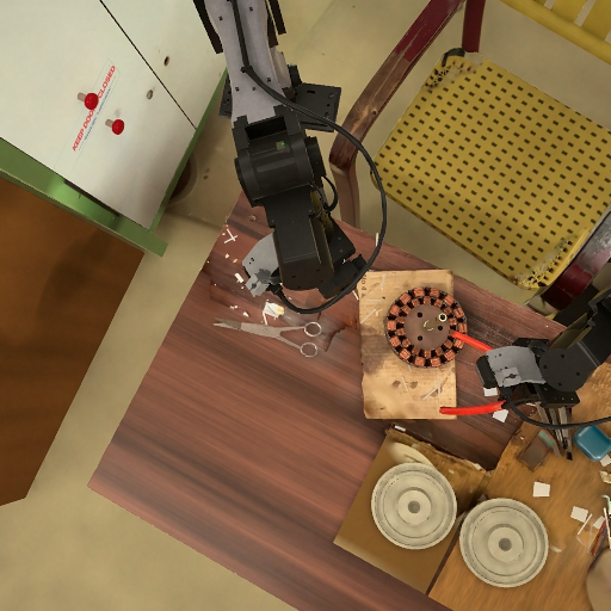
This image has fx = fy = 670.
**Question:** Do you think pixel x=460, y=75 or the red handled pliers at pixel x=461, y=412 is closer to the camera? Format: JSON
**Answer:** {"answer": "red handled pliers at pixel x=461, y=412"}

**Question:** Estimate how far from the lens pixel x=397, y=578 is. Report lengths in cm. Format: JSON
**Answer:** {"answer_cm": 107.8}

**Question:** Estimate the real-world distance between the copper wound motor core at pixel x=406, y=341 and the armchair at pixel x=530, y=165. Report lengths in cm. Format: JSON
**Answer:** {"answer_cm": 58.3}

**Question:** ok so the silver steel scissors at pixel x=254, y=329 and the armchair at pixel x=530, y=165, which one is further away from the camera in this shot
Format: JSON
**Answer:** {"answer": "armchair"}

